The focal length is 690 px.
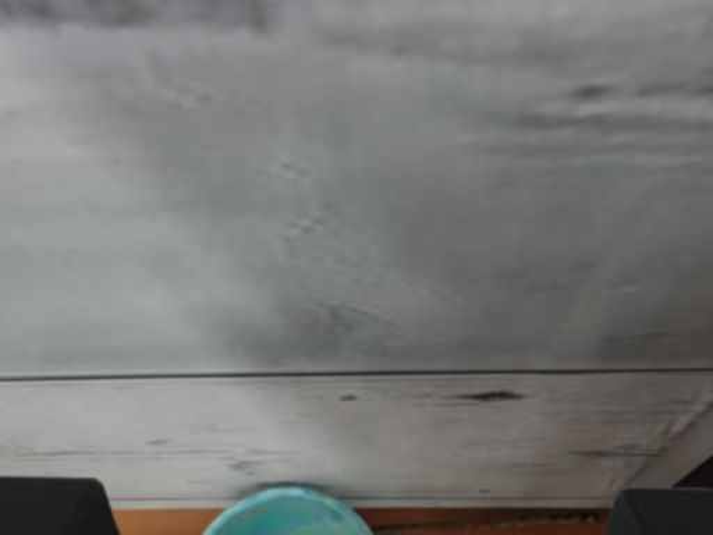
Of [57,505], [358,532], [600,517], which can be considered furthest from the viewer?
[600,517]

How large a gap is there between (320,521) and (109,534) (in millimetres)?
176

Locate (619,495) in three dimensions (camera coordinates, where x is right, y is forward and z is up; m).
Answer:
(0.019, 0.050, -0.016)

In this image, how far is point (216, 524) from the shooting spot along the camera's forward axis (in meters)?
0.199

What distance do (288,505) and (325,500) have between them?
0.59 inches

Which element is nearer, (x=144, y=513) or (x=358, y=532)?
(x=358, y=532)

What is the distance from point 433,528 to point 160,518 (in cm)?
9.4

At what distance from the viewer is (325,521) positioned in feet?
0.710

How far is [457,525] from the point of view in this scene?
232 millimetres

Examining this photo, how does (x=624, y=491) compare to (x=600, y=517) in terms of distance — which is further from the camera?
(x=600, y=517)

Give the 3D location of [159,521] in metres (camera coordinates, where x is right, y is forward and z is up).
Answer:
(-0.068, 0.240, -0.088)

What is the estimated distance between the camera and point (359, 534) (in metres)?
0.201

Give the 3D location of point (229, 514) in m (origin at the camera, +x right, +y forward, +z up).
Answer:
(-0.037, 0.201, -0.072)

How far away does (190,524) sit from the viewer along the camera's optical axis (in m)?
0.239

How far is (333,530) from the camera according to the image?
219mm

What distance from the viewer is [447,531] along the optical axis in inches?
9.09

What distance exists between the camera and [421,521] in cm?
23.3

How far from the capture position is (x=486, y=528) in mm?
230

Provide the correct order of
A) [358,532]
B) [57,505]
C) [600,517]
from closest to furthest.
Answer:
[57,505]
[358,532]
[600,517]

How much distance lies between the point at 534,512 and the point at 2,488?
8.34 inches

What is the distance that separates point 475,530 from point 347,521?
51 millimetres

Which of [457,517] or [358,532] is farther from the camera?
[457,517]

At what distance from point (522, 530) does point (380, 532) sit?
4.7cm
